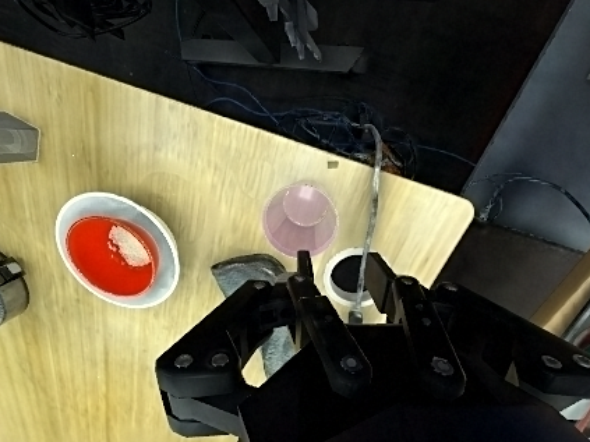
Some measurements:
**Question:** Is pixel column 200, row 364 nearer than 10cm to the camera or not? Answer in JSON.
**Answer:** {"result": true}

**Question:** Is the purple cup at column 304, row 198 nearer than 70cm to the camera or not? Answer in JSON.
**Answer:** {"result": true}

**Question:** Is pixel column 261, row 332 nearer than 8.1cm to the camera or not? Answer in JSON.
**Answer:** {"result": false}

**Question:** Is pixel column 193, row 218 nearer than 20cm to the camera or not? Answer in JSON.
**Answer:** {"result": false}

**Question:** Is pixel column 579, row 438 nearer than 6cm to the camera or not? Answer in JSON.
**Answer:** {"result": true}

**Question:** Is pixel column 205, row 307 nearer than 80cm to the camera or not? Answer in JSON.
**Answer:** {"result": true}

**Question:** Estimate the distance from the camera to pixel column 532, row 243. Answer in cm. Answer in JSON.
**Answer:** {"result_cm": 100.7}

**Question:** Depth estimate for pixel column 85, row 264, please. Answer in cm. Answer in JSON.
**Answer:** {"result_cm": 34.8}

